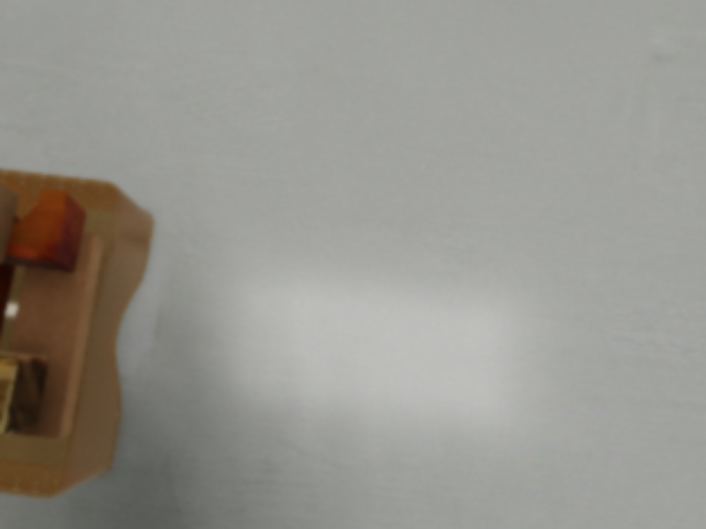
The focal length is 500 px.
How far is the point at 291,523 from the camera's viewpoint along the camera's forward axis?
0.29 metres

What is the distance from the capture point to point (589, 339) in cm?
34.3

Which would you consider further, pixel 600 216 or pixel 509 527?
pixel 600 216

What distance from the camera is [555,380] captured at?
33.4 centimetres

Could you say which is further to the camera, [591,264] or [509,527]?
[591,264]

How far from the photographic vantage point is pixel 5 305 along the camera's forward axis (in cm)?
20.8

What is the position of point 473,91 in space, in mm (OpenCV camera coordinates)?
(77, -120, 361)

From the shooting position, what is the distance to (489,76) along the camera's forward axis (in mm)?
366

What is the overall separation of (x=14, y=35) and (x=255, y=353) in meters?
0.27

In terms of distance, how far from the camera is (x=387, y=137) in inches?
13.47

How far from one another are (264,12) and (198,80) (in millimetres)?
71

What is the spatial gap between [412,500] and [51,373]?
0.696 feet

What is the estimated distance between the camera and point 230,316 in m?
0.30

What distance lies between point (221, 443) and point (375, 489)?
0.09m

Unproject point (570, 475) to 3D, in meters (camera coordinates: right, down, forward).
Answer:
(0.121, 0.123, 0.325)

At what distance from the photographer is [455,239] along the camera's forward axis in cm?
33.8
